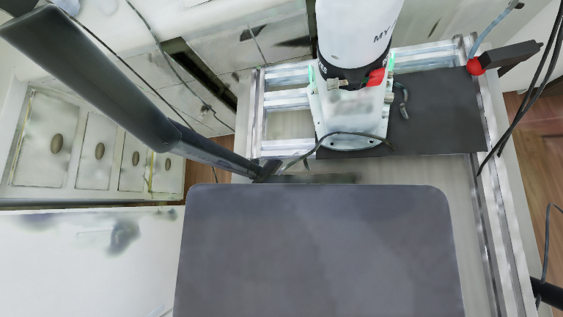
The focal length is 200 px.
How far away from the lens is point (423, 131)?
0.397 m

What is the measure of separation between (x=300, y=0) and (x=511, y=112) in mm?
1320

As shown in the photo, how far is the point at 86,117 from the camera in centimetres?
86.7

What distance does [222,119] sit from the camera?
43.18 inches

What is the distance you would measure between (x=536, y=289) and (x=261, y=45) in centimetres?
78.4

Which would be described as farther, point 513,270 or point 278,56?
point 278,56

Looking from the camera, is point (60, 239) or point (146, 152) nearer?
point (60, 239)

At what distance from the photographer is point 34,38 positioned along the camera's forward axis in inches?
4.58

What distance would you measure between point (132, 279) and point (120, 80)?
100.2cm

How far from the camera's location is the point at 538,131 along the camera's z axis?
3.317ft

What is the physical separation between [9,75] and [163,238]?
82.1cm

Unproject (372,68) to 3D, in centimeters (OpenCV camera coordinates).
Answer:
(14.5, -14.3, 31.3)

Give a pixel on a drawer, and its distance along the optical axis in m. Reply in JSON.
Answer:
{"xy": [97, 142], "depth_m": 0.902}

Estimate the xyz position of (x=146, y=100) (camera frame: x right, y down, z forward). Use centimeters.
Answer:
(-12.3, -5.3, 18.0)

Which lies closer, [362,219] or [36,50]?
[36,50]

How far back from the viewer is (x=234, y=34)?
56.1 centimetres

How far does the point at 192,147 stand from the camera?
0.789 feet

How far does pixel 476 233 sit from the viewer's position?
0.377 m
